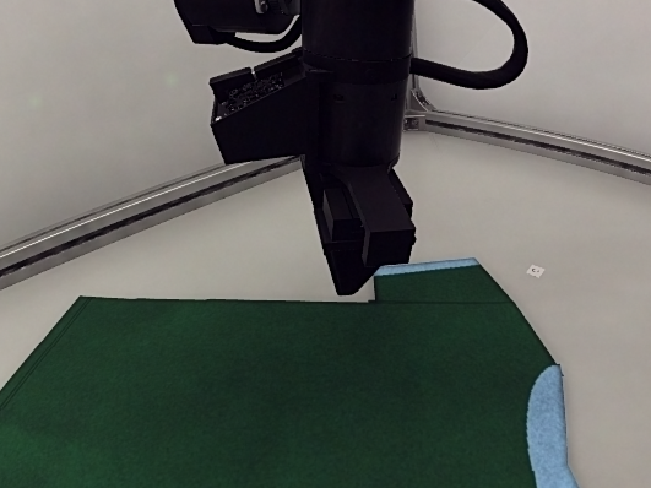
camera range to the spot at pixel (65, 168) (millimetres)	454
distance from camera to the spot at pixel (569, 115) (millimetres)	633
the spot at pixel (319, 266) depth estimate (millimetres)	422
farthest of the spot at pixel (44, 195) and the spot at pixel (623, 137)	spot at pixel (623, 137)
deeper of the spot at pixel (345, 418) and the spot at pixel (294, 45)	spot at pixel (294, 45)
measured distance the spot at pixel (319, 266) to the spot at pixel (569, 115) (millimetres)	534
